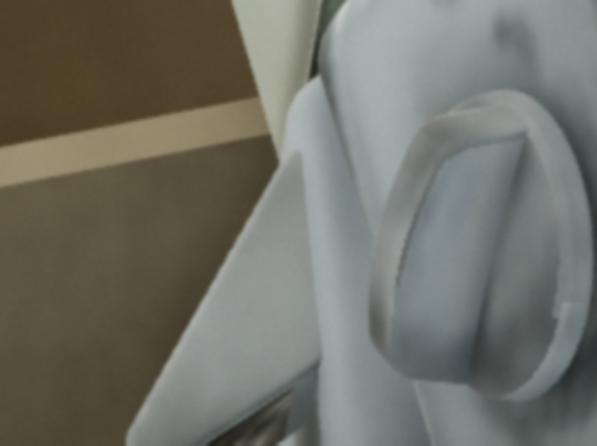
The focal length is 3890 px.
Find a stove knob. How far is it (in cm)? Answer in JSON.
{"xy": [472, 296], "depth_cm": 69.4}
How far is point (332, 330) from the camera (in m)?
0.77
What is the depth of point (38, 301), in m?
0.96
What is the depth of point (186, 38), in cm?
121.0
